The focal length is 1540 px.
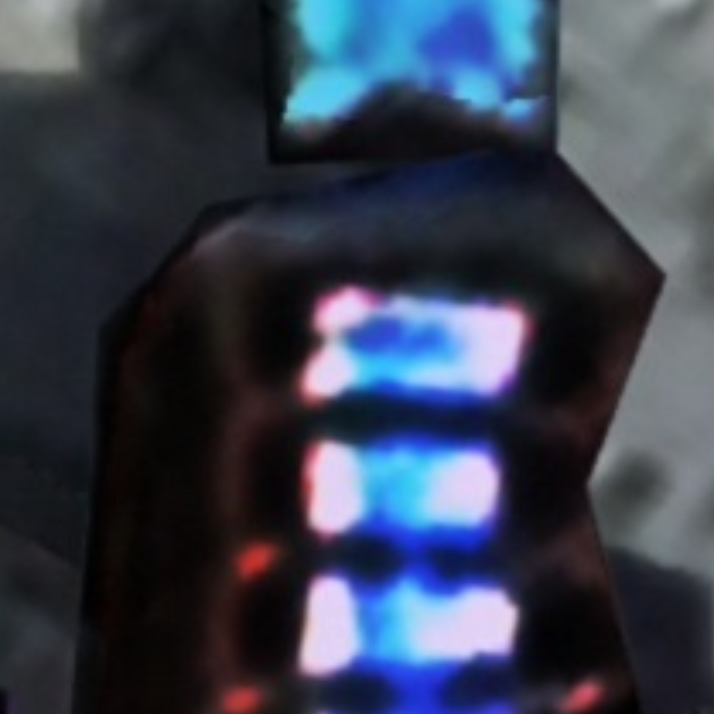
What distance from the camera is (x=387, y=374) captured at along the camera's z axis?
8.9 centimetres

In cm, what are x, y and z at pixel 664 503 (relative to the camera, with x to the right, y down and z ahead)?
(3.1, 1.5, 15.3)

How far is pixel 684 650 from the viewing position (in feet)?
0.503

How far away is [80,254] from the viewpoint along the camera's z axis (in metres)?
0.152

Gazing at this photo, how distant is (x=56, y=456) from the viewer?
152 millimetres

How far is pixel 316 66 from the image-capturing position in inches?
3.42

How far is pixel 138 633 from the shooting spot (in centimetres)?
8.8

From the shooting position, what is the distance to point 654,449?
15.3 centimetres

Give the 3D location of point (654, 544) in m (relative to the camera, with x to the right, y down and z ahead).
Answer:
(0.030, 0.019, 0.153)

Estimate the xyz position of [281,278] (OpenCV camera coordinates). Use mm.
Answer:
(-4, -5, 89)

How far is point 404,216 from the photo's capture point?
0.090 meters

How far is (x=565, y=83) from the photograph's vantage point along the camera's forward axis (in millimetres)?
153
